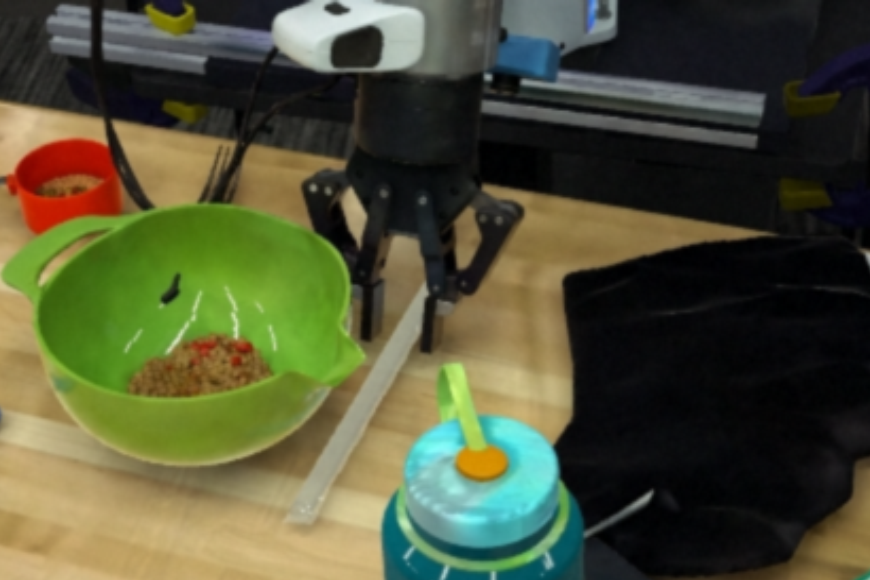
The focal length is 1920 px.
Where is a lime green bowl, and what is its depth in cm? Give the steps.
Pixel: (272, 283)
Endpoints: (42, 362), (352, 298)
Size in pixels = √((352 − 42)² + (362 − 298)²) = 317 px
Real size ≈ 19.1 cm
Distance from the camera = focal length × real size / size in pixels = 1920 × 19.1 / 317 = 115.7 cm
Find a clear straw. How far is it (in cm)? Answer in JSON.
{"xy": [393, 351], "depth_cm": 120.3}
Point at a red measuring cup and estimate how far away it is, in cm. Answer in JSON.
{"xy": [32, 166], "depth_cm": 136.1}
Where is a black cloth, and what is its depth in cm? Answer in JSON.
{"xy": [830, 340], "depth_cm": 115.4}
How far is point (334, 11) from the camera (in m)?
1.104
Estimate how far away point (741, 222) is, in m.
2.486
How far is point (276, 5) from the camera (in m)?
1.627
